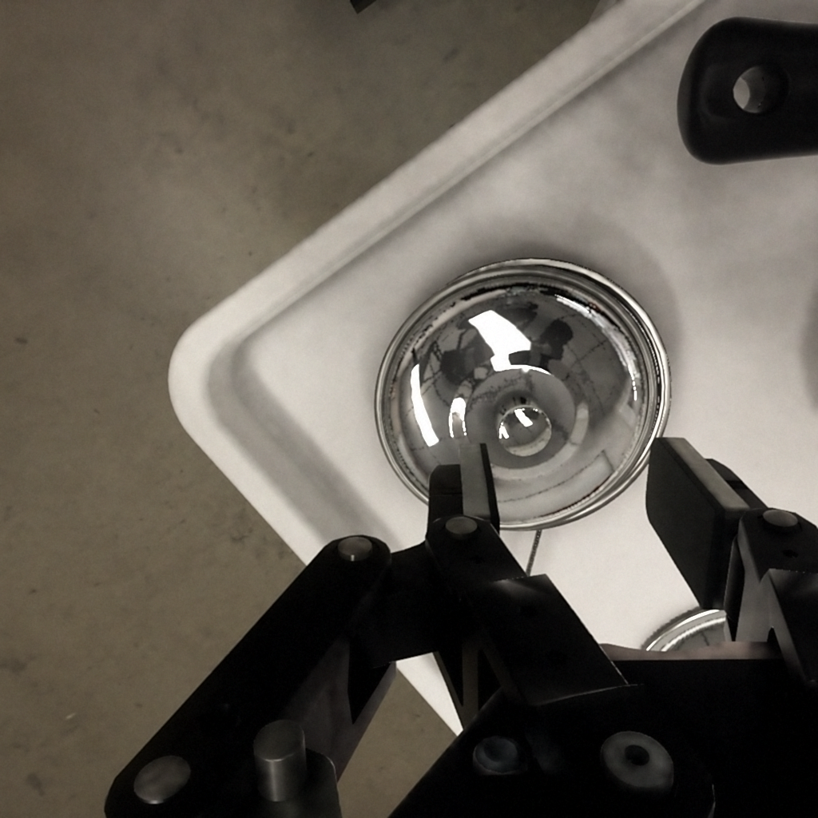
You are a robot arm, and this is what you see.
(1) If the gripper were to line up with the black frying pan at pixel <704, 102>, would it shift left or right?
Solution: right
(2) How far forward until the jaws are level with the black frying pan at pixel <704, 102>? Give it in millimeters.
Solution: 15 mm
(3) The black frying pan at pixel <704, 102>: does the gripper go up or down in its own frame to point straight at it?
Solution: up
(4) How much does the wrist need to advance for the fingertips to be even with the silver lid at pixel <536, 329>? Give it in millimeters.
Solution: 62 mm
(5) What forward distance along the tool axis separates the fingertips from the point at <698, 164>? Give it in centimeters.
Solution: 10.1 cm
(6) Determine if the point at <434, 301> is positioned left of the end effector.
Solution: yes
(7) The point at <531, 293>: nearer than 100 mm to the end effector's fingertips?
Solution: yes
